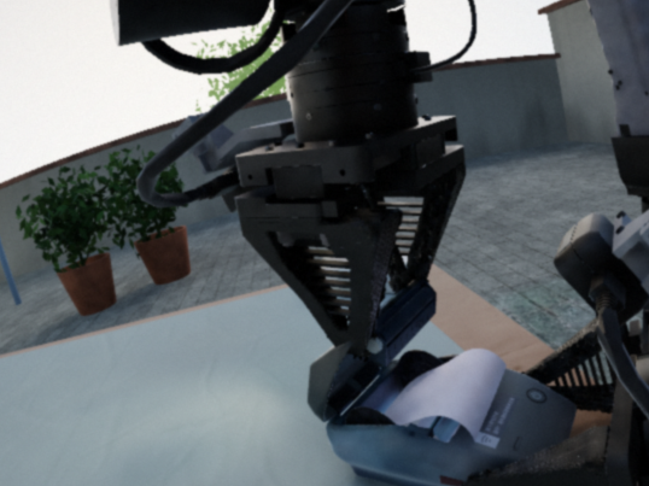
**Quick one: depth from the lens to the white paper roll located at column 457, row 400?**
The camera is 8.1 in from the white paper roll located at column 457, row 400.

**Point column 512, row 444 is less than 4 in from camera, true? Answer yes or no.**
No.

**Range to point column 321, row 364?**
8.9 in, roughly.

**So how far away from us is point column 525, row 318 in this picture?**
It's roughly 55.4 in from the lens.

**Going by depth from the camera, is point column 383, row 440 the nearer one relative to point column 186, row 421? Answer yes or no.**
Yes.

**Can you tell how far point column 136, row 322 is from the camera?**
24.8 in, roughly.

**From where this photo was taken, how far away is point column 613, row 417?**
Its depth is about 5.3 in.

